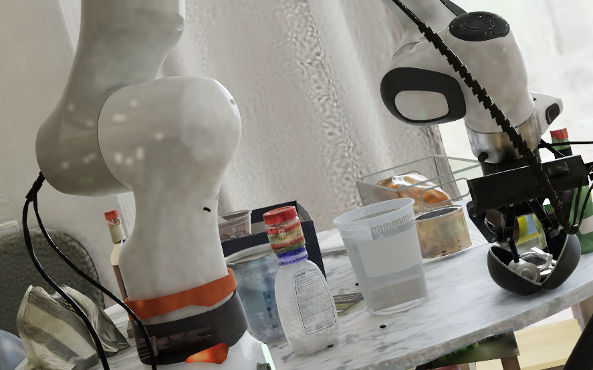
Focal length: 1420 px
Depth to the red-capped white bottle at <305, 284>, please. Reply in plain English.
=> Depth: 6.0 feet.
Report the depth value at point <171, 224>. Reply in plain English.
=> The depth is 4.7 feet.
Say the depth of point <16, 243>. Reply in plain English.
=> Looks like 11.8 feet.
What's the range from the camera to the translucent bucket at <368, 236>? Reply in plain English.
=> 6.3 feet.
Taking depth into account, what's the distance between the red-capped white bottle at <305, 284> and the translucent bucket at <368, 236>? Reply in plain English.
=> approx 0.4 feet
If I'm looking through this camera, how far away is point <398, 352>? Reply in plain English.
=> The camera is 5.7 feet from point <398, 352>.
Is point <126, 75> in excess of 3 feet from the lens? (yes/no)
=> yes
